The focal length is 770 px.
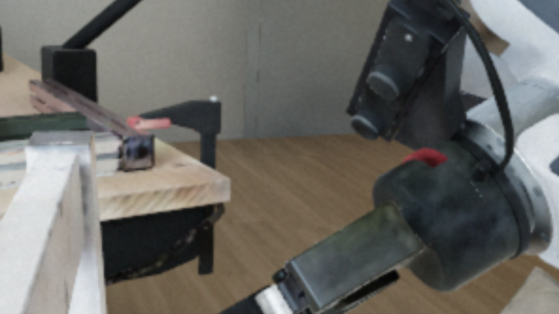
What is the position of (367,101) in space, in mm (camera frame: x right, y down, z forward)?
(52, -33, 467)

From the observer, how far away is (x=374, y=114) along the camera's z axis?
0.474 metres

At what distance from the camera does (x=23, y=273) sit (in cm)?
22.2

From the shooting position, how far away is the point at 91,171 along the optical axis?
0.360m

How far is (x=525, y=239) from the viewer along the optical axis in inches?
16.13

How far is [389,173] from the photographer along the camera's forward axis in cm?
42.1

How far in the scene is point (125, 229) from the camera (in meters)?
0.822

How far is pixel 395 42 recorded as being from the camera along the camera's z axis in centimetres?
39.3

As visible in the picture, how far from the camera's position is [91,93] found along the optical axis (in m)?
1.195

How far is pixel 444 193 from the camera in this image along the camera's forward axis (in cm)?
39.8

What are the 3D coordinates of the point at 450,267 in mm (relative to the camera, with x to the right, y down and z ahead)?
(86, 57, 398)

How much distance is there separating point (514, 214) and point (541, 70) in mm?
90

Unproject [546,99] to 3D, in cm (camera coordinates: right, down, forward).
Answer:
(13.9, -3.0, 41.7)
